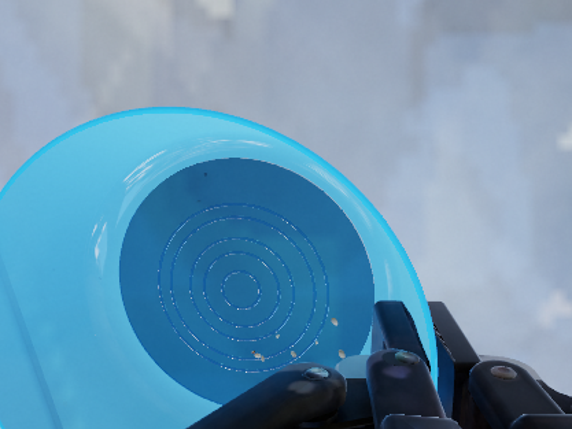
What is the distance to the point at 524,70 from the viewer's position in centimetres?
20.0

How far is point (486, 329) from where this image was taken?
221mm

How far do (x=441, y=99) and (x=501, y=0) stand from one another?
3.4 centimetres

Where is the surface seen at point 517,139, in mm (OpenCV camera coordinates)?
(73, -24, 205)

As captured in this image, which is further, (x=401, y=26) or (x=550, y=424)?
(x=401, y=26)

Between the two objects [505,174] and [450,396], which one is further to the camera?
[505,174]

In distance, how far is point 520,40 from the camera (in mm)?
198

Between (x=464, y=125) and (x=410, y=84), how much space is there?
0.022 meters

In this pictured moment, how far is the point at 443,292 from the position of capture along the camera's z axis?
22.1 centimetres

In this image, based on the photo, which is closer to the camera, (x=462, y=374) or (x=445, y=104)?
(x=462, y=374)

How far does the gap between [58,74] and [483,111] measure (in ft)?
0.491

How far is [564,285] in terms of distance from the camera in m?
0.212

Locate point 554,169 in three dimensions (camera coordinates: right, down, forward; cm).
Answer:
(8.5, -1.4, 20.4)

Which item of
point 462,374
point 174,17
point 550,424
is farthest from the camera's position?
point 174,17

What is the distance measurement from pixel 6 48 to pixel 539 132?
0.621 feet

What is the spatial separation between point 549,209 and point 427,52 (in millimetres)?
63

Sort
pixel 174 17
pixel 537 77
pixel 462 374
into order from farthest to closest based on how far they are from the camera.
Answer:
pixel 174 17 > pixel 537 77 > pixel 462 374

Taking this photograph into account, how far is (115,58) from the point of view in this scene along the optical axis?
0.752ft

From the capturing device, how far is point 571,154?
202 millimetres

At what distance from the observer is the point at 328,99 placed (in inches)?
8.44

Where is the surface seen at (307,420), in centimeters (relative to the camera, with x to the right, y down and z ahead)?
(0.4, 3.5, 11.0)

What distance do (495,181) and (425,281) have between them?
0.134 feet

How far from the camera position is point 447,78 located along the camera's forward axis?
0.205 m
